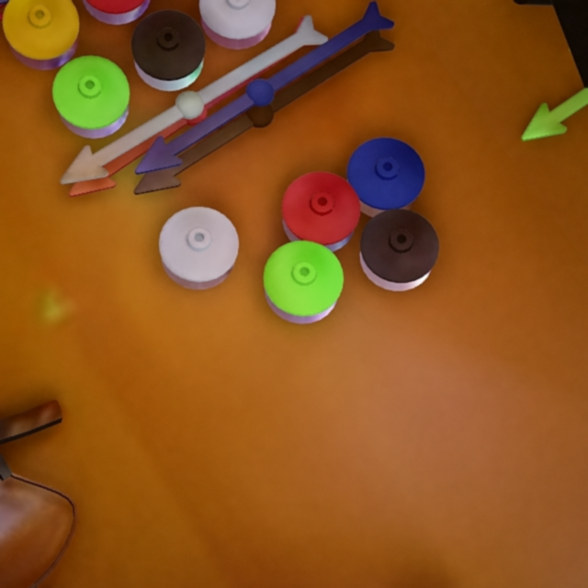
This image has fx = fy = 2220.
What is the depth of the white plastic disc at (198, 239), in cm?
69.5
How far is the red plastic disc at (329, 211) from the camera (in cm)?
68.3
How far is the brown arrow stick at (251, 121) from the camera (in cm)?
74.0
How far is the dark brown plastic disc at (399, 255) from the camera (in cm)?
69.5
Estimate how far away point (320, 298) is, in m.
0.677
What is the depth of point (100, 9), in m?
0.710
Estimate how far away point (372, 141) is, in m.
0.698
